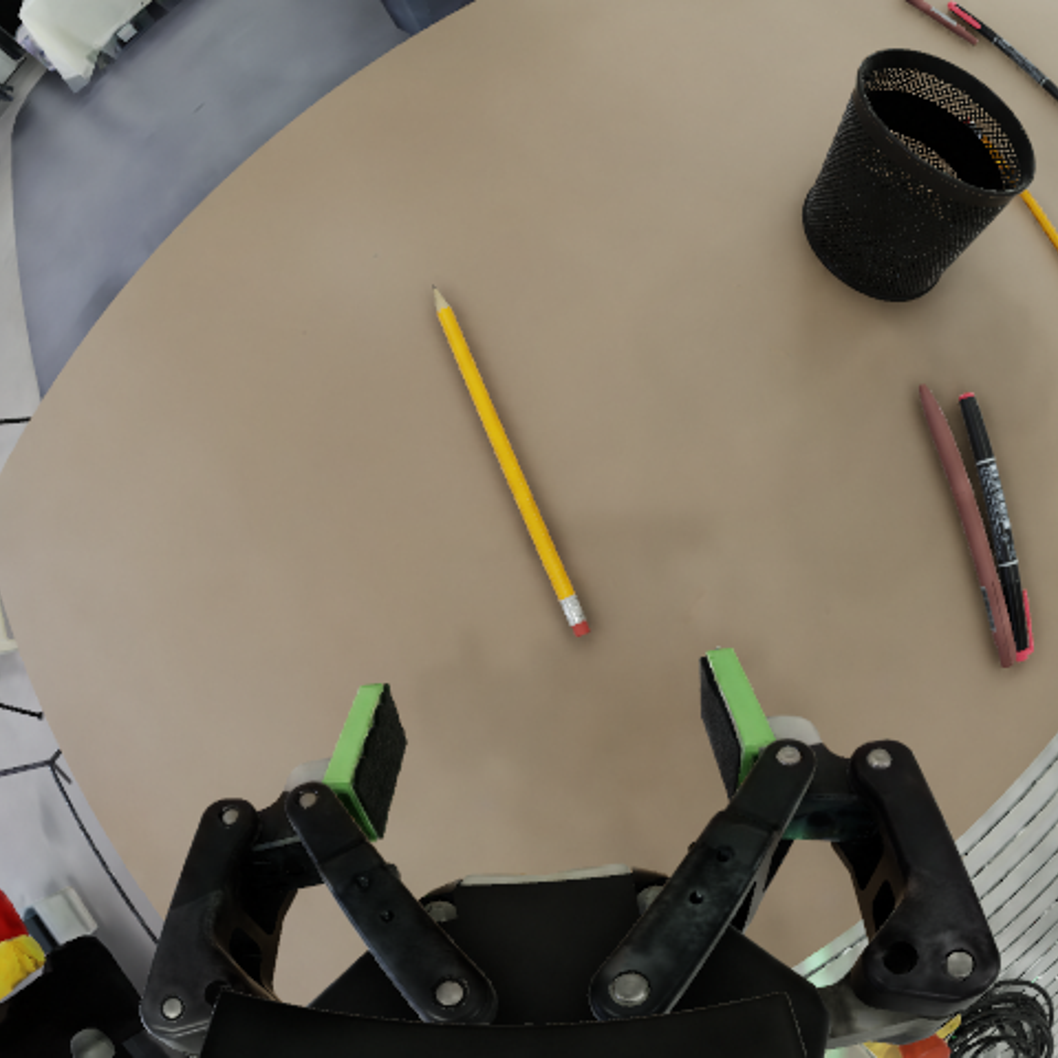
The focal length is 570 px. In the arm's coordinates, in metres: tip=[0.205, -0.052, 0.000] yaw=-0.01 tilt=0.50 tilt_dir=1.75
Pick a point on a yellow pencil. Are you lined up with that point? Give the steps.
Yellow pencil: pixel (554, 569)
Where the gripper would land: (575, 637)
Gap right in the picture ~ -0.005 m
Gap up in the picture ~ 0.030 m
Picture right, in the arm's axes = (cos(yaw), sin(yaw)) = (cos(-0.01), sin(-0.01)) = (1.000, -0.010)
Picture up, in the arm's axes = (-sin(yaw), cos(yaw)) = (0.010, 1.000)
Move = gap right * picture right + gap up * picture up = -0.005 * (1.000, -0.010) + 0.030 * (0.010, 1.000) = (-0.005, 0.030) m
Goal = tip + move = (0.205, -0.052) + (-0.005, 0.030) = (0.200, -0.022) m
Distance to move = sqrt((-0.005)**2 + 0.030**2) = 0.030 m
Lined up (within 0.02 m)? 0.030 >= 0.02, so no
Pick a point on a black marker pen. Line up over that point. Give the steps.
Black marker pen: pixel (988, 466)
Where the gripper would land: (575, 637)
Gap right in the picture ~ 0.205 m
Gap up in the picture ~ 0.052 m
Picture right, in the arm's axes = (cos(yaw), sin(yaw)) = (cos(-0.01), sin(-0.01)) = (1.000, -0.010)
Picture up, in the arm's axes = (-sin(yaw), cos(yaw)) = (0.010, 1.000)
Move = gap right * picture right + gap up * picture up = 0.205 * (1.000, -0.010) + 0.052 * (0.010, 1.000) = (0.206, 0.050) m
Goal = tip + move = (0.205, -0.052) + (0.206, 0.050) = (0.411, -0.002) m
Distance to move = sqrt(0.206**2 + 0.050**2) = 0.212 m
Already lined up (within 0.02 m)? 0.212 >= 0.02, so no
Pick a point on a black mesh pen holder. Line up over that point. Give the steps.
Black mesh pen holder: pixel (895, 221)
Where the gripper would land: (575, 637)
Gap right in the picture ~ 0.157 m
Gap up in the picture ~ 0.151 m
Picture right, in the arm's axes = (cos(yaw), sin(yaw)) = (cos(-0.01), sin(-0.01)) = (1.000, -0.010)
Picture up, in the arm's axes = (-sin(yaw), cos(yaw)) = (0.010, 1.000)
Move = gap right * picture right + gap up * picture up = 0.157 * (1.000, -0.010) + 0.151 * (0.010, 1.000) = (0.159, 0.149) m
Goal = tip + move = (0.205, -0.052) + (0.159, 0.149) = (0.364, 0.097) m
Distance to move = sqrt(0.159**2 + 0.149**2) = 0.218 m
Already lined up (within 0.02 m)? 0.218 >= 0.02, so no
